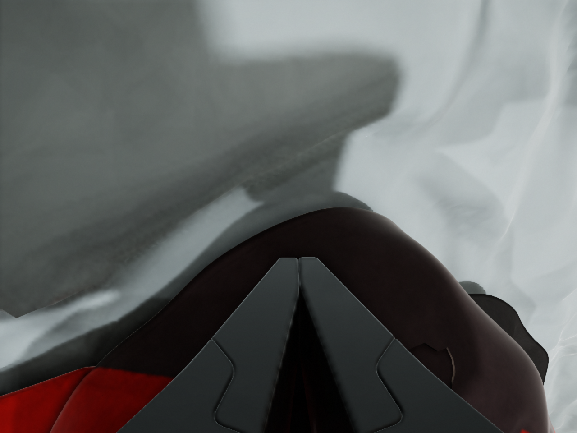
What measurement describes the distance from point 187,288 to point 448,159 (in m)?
0.107

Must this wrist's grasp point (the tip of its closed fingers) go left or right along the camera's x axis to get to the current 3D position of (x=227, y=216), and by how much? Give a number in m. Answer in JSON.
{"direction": "left", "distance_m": 0.020}

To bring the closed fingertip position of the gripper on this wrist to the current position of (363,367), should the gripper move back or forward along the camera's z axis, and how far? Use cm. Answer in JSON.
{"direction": "back", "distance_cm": 4.1}

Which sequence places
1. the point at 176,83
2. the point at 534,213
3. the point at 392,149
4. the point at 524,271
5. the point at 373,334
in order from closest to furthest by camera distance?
the point at 373,334
the point at 176,83
the point at 392,149
the point at 534,213
the point at 524,271

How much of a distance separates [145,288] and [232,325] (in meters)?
0.065

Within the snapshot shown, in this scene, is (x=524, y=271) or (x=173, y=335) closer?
(x=173, y=335)

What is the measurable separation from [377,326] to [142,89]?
0.063 meters

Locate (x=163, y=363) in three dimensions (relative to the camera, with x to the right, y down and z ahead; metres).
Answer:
(-0.031, 0.036, 0.099)

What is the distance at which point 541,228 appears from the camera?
0.210 meters

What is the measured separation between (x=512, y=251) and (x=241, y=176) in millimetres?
190

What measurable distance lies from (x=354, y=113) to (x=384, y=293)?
0.147 ft

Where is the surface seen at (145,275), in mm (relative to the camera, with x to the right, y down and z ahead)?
(-41, 17, 115)

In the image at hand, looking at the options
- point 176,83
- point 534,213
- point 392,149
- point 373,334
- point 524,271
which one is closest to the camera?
point 373,334

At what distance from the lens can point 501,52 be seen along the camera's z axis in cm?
11.4

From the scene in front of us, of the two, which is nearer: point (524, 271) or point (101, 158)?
point (101, 158)

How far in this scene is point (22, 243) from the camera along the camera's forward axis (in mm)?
79

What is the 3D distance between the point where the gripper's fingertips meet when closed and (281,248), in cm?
1.7

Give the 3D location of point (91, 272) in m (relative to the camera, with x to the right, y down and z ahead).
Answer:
(-0.048, 0.014, 0.098)

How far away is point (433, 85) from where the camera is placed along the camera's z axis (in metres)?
0.106

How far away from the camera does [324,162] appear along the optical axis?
0.124 m

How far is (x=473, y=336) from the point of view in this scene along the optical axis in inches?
3.91

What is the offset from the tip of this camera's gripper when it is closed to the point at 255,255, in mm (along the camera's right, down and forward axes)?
(-11, -4, 16)

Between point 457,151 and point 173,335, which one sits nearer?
point 173,335

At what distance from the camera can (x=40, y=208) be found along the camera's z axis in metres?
0.078

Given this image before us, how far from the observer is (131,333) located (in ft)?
0.410

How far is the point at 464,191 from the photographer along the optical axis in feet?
0.531

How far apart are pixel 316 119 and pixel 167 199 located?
39 mm
